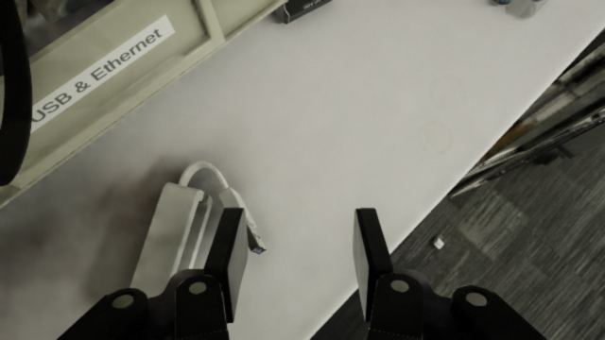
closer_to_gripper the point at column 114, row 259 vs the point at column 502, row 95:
the point at column 114, row 259
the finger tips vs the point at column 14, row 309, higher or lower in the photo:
higher
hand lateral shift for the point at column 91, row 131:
9 centimeters to the left
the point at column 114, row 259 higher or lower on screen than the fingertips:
lower
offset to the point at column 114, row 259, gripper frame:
9 centimeters to the left, 4 centimeters down and 3 centimeters forward
